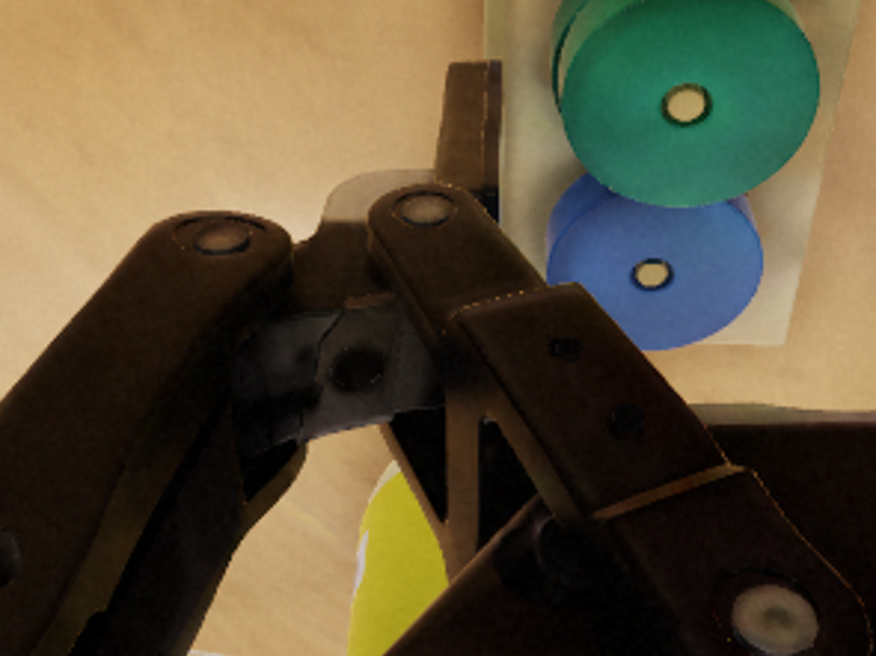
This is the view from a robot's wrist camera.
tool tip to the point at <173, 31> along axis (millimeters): 38
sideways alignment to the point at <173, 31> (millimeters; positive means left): 82
